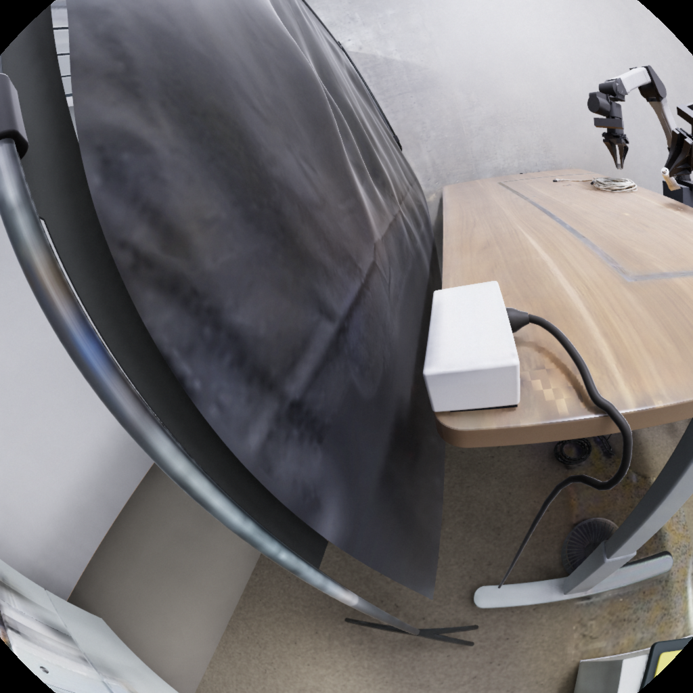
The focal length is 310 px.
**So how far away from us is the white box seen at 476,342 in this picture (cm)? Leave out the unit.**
22.7

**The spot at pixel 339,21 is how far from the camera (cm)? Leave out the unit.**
94.7

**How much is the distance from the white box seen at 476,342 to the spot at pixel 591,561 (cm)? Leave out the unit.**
66.5

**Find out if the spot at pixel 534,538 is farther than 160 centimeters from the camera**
No.

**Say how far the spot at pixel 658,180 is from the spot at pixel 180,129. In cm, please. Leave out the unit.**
201.8

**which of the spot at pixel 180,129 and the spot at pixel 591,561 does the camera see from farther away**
spot at pixel 591,561

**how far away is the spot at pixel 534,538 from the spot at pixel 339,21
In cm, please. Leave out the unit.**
233.7

